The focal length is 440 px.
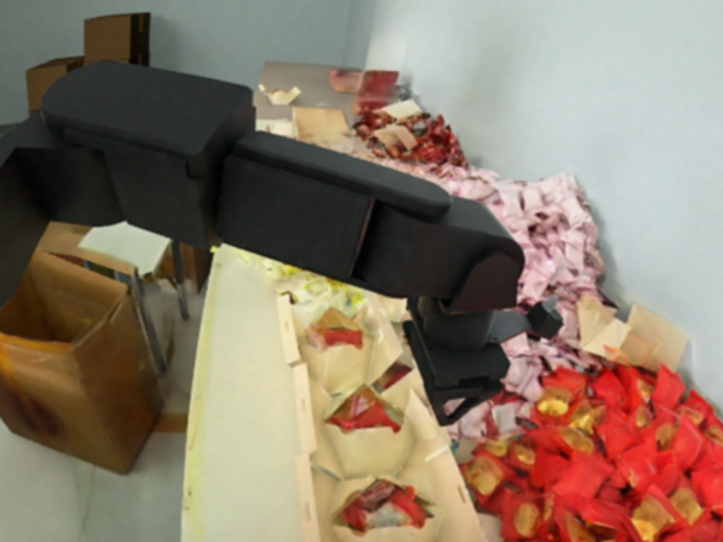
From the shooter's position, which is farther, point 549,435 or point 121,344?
point 121,344

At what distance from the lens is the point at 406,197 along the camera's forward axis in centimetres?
27.2

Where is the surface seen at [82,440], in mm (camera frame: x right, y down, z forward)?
(-807, 471, 1031)

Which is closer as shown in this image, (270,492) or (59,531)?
(270,492)

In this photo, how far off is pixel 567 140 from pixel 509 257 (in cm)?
70.4

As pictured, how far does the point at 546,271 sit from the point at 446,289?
0.42m

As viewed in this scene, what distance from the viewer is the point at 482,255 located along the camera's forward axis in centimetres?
28.8

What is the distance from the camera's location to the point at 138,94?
26.7cm

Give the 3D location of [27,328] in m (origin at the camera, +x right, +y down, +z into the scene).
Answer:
(-1.138, 0.178, 1.198)

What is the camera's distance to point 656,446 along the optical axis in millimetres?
414

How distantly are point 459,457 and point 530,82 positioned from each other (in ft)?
2.92

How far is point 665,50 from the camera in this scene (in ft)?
1.81

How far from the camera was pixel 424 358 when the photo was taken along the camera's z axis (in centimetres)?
36.5

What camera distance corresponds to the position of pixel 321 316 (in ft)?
2.03

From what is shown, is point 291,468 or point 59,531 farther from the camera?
point 59,531

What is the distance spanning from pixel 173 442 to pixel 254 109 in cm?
125.0

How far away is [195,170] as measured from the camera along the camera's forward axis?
0.832ft
